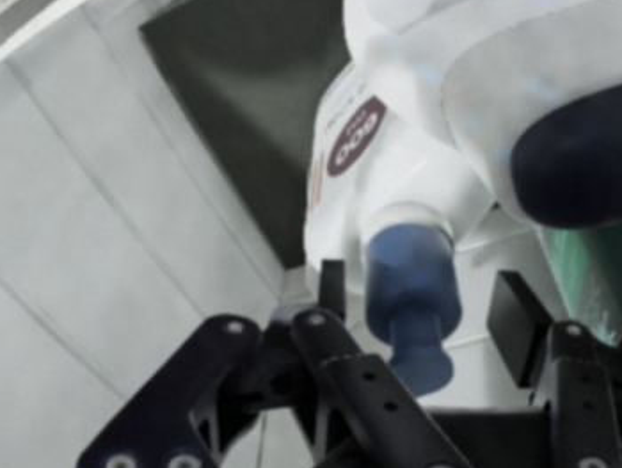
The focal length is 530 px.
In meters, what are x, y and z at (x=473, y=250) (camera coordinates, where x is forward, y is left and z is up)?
(0.333, -0.105, -0.010)

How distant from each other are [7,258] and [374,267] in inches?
5.01

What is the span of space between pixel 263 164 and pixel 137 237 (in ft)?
0.390

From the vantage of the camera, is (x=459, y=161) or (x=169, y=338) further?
(x=169, y=338)

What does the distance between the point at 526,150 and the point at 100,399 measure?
18.0 centimetres

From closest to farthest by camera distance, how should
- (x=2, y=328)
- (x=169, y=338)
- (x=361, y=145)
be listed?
(x=2, y=328) < (x=361, y=145) < (x=169, y=338)

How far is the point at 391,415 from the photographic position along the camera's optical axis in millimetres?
84

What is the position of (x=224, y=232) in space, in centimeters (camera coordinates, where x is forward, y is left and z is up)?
(33.0, 5.4, 0.1)

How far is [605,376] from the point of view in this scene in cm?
9.4

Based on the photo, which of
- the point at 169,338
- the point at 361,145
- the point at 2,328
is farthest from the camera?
the point at 169,338

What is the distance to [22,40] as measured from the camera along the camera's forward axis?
0.674 m

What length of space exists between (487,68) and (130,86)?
9.20 inches

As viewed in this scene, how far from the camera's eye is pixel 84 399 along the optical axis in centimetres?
18.2

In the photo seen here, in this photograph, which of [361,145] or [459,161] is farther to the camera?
[361,145]

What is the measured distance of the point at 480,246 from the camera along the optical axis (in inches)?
13.16

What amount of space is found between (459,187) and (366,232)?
0.035 m

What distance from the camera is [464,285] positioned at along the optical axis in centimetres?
31.4

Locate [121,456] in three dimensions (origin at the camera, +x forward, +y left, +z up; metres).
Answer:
(0.076, 0.030, -0.035)

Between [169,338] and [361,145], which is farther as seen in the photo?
[169,338]

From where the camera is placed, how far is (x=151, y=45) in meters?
0.293

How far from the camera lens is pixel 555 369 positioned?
0.328 feet

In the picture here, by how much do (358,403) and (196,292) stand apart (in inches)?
8.05

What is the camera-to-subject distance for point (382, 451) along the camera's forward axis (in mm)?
76
